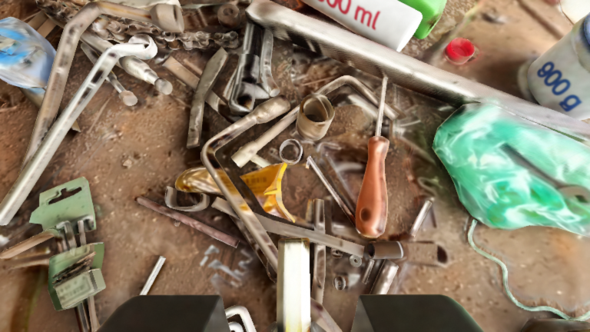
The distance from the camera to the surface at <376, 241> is 8.8 inches.
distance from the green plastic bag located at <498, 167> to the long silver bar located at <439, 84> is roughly 4.6 inches
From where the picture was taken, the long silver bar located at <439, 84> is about 10.6 inches away.
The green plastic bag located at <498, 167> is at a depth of 8.8 inches.
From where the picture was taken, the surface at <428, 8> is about 11.0 inches away.
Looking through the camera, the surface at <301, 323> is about 4.8 inches away.
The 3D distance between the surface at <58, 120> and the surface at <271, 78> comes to 8.8 inches.
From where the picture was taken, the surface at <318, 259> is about 8.5 inches away.
